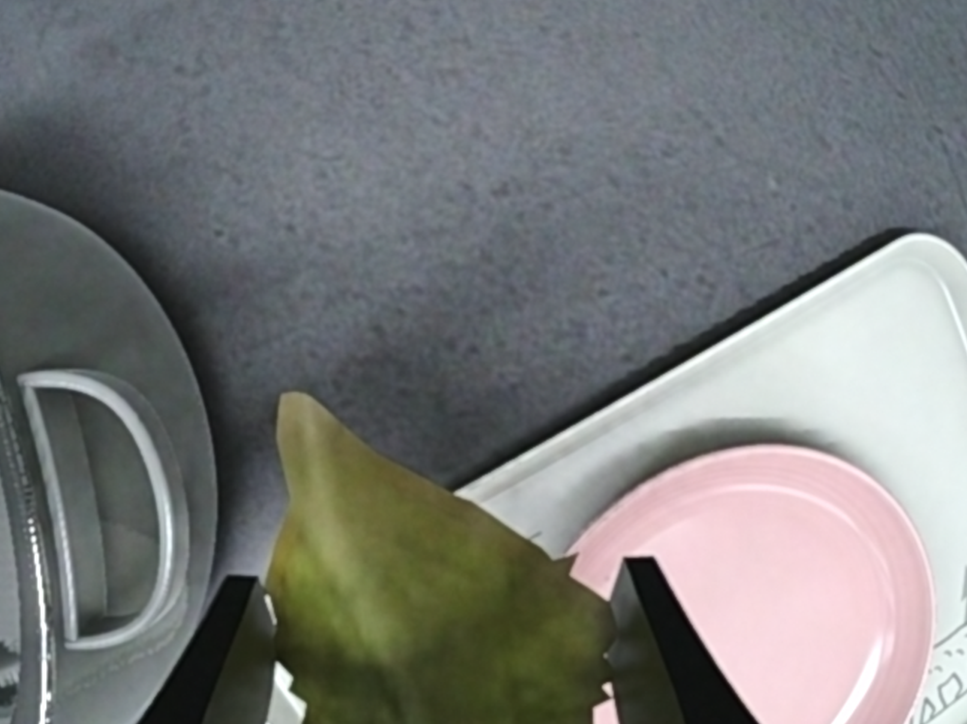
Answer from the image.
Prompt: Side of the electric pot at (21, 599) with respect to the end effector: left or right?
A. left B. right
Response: A. left

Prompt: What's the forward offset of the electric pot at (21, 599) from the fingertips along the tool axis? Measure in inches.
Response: 0.4 inches

